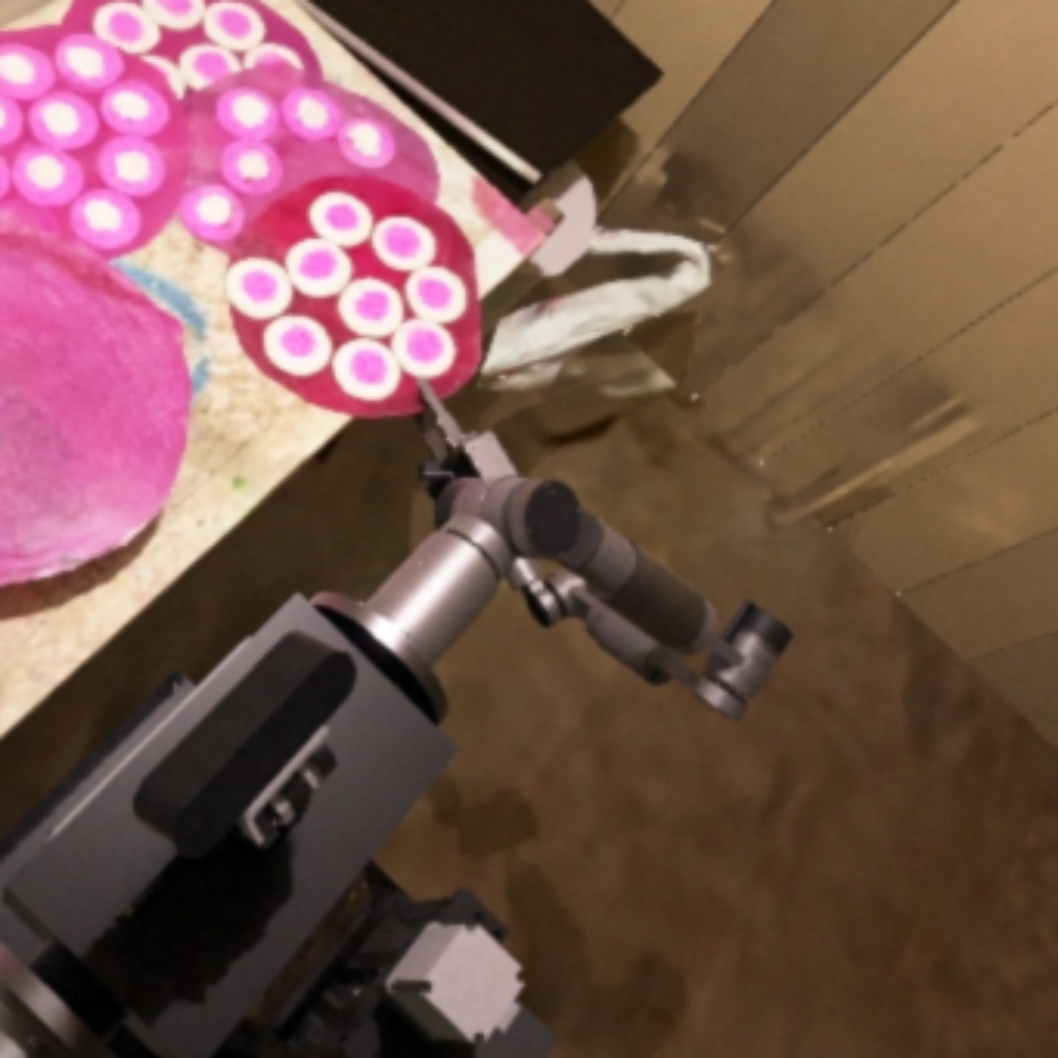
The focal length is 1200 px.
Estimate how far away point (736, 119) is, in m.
2.188
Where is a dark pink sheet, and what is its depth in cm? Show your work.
Location: (336, 311)
Opposite edges: (230, 307), (477, 286)
Apparent size = sqrt((477 - 230)^2 + (307 - 286)^2) = 248 px
Real size: about 33.7 cm
Depth = focal length * real size / apparent size = 1200 * 33.7 / 248 = 163.1 cm
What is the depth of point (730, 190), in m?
2.300
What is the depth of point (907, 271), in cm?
216.3
